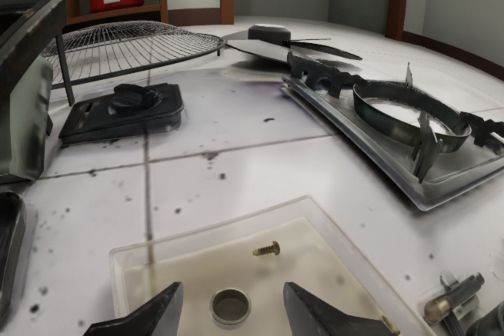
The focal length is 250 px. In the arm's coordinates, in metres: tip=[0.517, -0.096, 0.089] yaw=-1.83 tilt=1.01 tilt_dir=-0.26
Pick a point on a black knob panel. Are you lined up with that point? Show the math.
Black knob panel: at (161, 104)
Spot straight below the gripper: (232, 304)
Gap right in the picture ≈ -0.054 m
Gap up in the picture ≈ 0.148 m
Picture right, in the arm's axes = (cos(yaw), sin(yaw)) = (cos(-1.83), sin(-1.83)) = (-0.256, -0.967)
Picture up, in the arm's axes = (-sin(yaw), cos(yaw)) = (0.967, -0.256)
Move = gap right × picture right + gap up × picture up = -0.054 × (-0.256, -0.967) + 0.148 × (0.967, -0.256) = (0.157, 0.014) m
New position = tip + move = (0.517, -0.096) + (0.157, 0.014) = (0.674, -0.082) m
Length of the move = √(0.157² + 0.014²) = 0.158 m
Lined up (within 0.02 m)? 0.158 ≥ 0.02, so no
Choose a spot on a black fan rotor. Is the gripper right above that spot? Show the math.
Black fan rotor: at (269, 39)
Spot straight below the gripper: (232, 304)
Gap right in the picture ≈ 0.077 m
Gap up in the picture ≈ 0.431 m
Picture right, in the arm's axes = (cos(yaw), sin(yaw)) = (cos(-1.83), sin(-1.83)) = (-0.256, -0.967)
Picture up, in the arm's axes = (-sin(yaw), cos(yaw)) = (0.967, -0.256)
Move = gap right × picture right + gap up × picture up = 0.077 × (-0.256, -0.967) + 0.431 × (0.967, -0.256) = (0.397, -0.185) m
New position = tip + move = (0.517, -0.096) + (0.397, -0.185) = (0.914, -0.281) m
Length of the move = √(0.397² + (-0.185)²) = 0.438 m
Lined up (within 0.02 m)? 0.438 ≥ 0.02, so no
